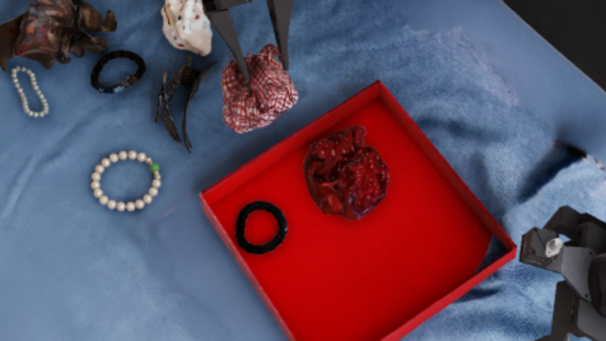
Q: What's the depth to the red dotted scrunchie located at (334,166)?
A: 1.61 metres.
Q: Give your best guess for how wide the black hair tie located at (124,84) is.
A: 0.06 metres.
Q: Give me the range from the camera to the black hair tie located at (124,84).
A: 1.66 metres.
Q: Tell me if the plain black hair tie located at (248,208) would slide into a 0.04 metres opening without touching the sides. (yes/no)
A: No.
